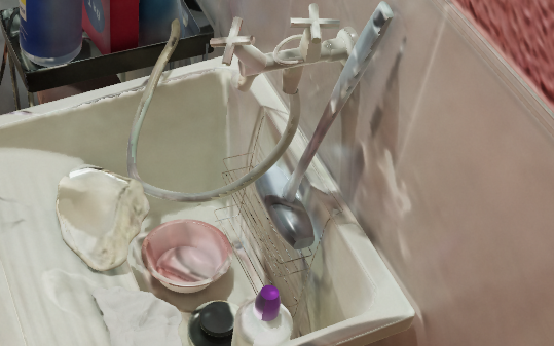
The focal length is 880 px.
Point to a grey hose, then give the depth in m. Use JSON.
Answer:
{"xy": [197, 196], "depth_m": 1.310}

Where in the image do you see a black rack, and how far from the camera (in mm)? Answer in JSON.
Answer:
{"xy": [39, 79], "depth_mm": 1413}

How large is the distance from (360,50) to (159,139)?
0.506 metres

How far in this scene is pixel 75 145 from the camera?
4.530 feet

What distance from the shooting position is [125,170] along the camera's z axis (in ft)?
4.789

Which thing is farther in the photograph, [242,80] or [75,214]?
[75,214]

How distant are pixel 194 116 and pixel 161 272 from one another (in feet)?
0.872

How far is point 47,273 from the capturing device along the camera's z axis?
46.51 inches

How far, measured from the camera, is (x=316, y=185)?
124.2 centimetres

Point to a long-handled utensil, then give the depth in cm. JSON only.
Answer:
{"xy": [281, 193], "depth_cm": 127.5}

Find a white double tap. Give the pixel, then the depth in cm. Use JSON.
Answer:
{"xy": [252, 56], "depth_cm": 103.9}

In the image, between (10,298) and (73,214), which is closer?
(10,298)

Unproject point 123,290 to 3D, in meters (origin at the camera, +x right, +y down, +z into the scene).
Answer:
(-0.211, 0.161, 1.198)

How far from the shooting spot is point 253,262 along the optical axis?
1495mm

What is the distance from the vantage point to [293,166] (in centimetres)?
128.6

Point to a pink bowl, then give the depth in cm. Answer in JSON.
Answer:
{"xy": [195, 261], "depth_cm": 147.8}

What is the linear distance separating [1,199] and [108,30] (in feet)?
1.155

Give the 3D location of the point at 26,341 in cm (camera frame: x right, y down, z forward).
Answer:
(-31.6, 21.2, 108.7)

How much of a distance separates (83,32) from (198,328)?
0.567m

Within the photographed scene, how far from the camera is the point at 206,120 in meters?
1.465

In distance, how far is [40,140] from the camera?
1.345 m

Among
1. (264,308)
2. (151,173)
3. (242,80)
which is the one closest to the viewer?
(242,80)
